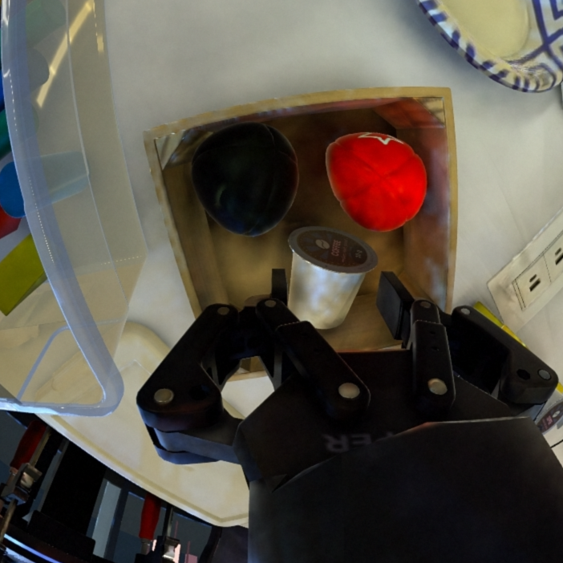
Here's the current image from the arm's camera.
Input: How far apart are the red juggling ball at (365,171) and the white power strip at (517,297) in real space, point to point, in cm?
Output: 21.0cm
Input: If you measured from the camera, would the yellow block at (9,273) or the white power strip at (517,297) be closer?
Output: the yellow block
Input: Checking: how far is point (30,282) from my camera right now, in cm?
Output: 16.0cm
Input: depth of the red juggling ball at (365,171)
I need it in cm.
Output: 12.5cm
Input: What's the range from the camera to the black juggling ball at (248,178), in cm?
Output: 12.4cm
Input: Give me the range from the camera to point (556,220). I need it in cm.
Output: 19.2cm
